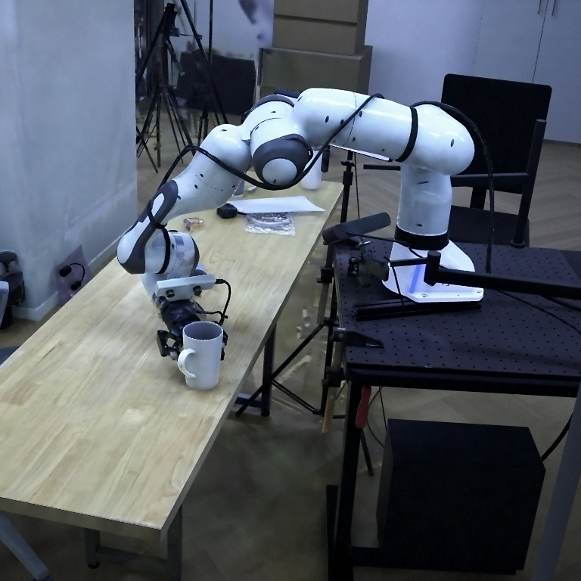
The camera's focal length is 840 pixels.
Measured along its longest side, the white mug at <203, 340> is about 0.15 meters.
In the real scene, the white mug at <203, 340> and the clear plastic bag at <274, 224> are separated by 0.98 meters, point to point.
